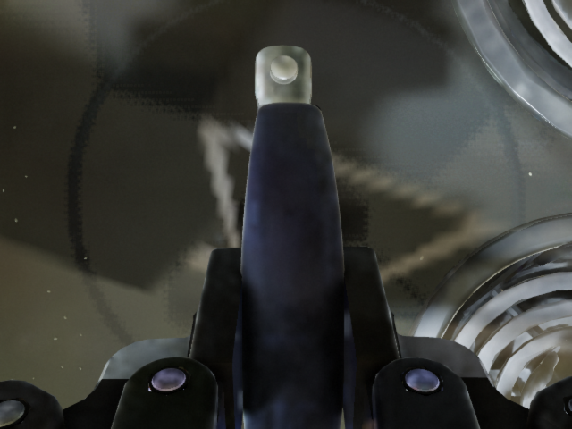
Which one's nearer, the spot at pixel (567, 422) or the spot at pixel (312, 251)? The spot at pixel (567, 422).
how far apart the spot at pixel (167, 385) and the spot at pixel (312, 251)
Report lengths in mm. 37 mm.
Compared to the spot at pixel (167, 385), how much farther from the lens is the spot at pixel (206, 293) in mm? 26 mm.
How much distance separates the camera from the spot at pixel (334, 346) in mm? 98 mm.
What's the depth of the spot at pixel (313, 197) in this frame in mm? 102 mm.
